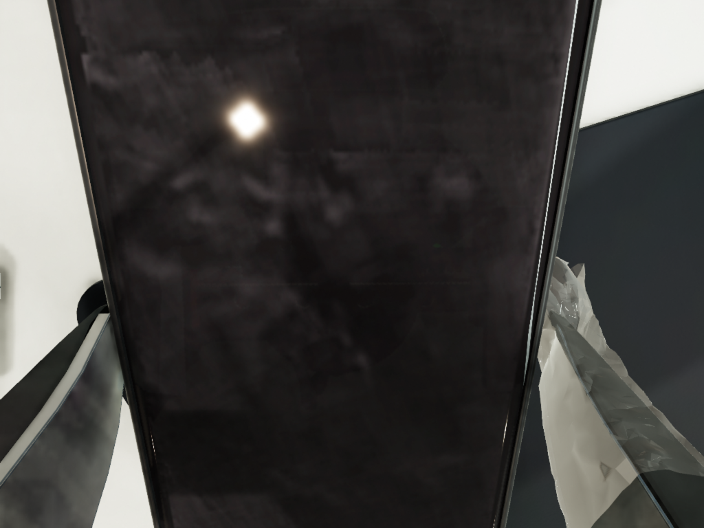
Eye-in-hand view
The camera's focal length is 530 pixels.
1. How far off is the spot at pixel (265, 476) from the spot at pixel (254, 116)? [cm] Round it.
8
2. How far back from the lens is the spot at pixel (321, 401)? [cm] Round it.
11
3. What's the range from the camera to the spot at pixel (416, 236)? [cm] Round it.
9
4. For the spot at pixel (568, 199) and the spot at pixel (265, 476), which is farther from the camera?
spot at pixel (568, 199)
5. From where this photo was taken, how far away is the spot at pixel (254, 116)? [cm] Round it.
8
